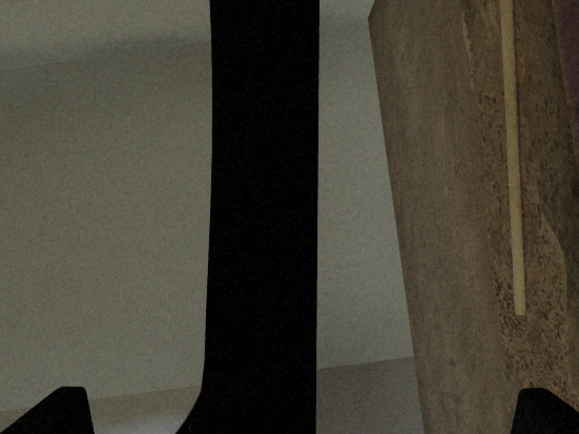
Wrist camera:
how far away is the spot at (314, 431) from the camera in this shot
Measure in centimetres. Just the number.
Answer:
12.0
how far apart the spot at (220, 399) and the spot at (259, 427)
Measure in centimetres. Just the number.
Answer:
2.2
Is the spot at (259, 427) at a shallower depth than the spot at (309, 296)? Answer yes or no.
Answer:
No
what depth is the spot at (220, 399) at
Measure in centimetres. Just the number.
Answer:
11.9
i need the depth for the spot at (245, 348)
Measure in centimetres. Just the number.
Answer:
11.8
What distance separates the spot at (245, 348) from the spot at (211, 241)? Measure in centimetres. Just the number.
Answer:
1.8
